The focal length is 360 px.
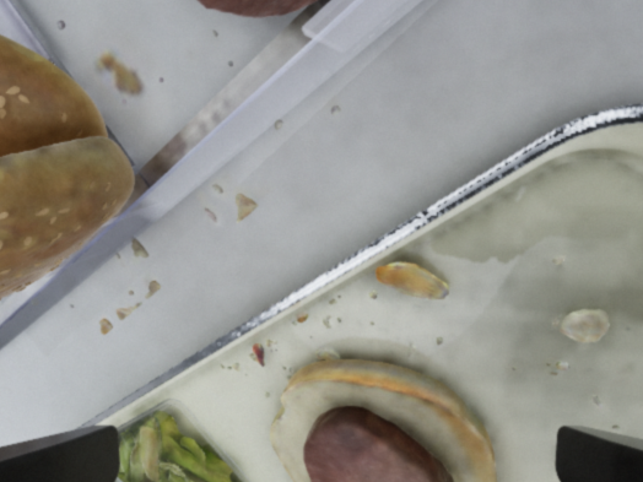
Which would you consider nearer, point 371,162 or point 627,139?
point 627,139

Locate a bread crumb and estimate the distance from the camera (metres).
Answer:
(587, 330), 0.106 metres

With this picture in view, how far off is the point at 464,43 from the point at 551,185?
1.82 inches

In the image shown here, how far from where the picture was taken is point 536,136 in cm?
10.1

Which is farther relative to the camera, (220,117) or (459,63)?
(220,117)

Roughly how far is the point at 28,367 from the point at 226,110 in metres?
0.23

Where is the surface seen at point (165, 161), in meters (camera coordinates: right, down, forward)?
(-0.060, -0.031, 0.142)

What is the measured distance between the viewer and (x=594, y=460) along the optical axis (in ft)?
0.19

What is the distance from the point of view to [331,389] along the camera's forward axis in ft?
0.44

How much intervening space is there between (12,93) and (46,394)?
224 millimetres

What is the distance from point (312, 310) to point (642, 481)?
0.10 meters

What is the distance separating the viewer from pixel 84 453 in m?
0.06

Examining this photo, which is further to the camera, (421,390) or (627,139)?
(421,390)

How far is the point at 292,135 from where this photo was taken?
0.406ft

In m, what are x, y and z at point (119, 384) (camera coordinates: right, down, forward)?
(-0.116, 0.083, 0.206)

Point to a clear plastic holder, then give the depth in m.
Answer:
[311,59], 0.089 m

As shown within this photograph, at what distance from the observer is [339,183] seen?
124 mm

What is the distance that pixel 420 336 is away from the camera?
5.12 inches

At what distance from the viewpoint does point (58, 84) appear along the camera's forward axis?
106 millimetres
